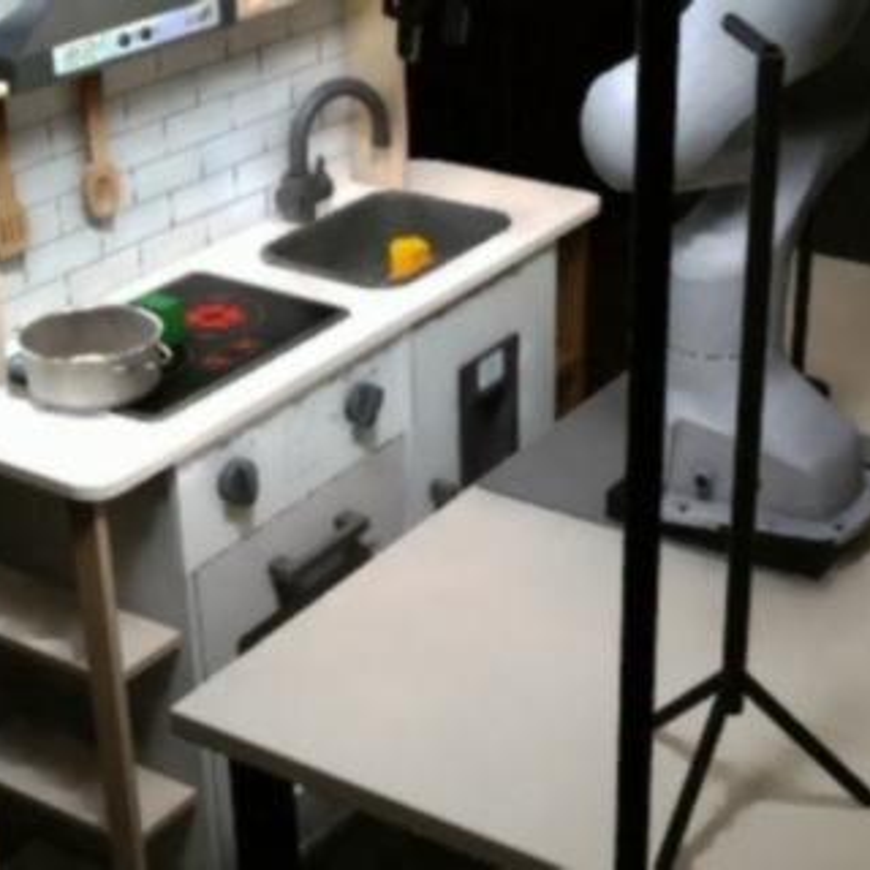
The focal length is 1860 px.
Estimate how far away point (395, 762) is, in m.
1.334
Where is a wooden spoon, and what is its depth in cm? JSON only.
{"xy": [99, 186], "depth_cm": 171.7}
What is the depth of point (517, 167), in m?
3.456
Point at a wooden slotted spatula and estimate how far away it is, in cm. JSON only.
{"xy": [6, 235], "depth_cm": 162.9}
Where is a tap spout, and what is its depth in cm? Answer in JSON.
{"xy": [343, 82], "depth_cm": 194.2}
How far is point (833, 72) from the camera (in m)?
1.492
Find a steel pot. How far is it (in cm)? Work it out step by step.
Location: (66, 346)
Opposite edges: (27, 374), (160, 338)
Size in pixels = √((160 − 27)² + (374 − 338)²) = 138 px
Physical size ≈ 11.2 cm
Distance = focal length × physical size / size in pixels = 1860 × 11.2 / 138 = 151.0 cm
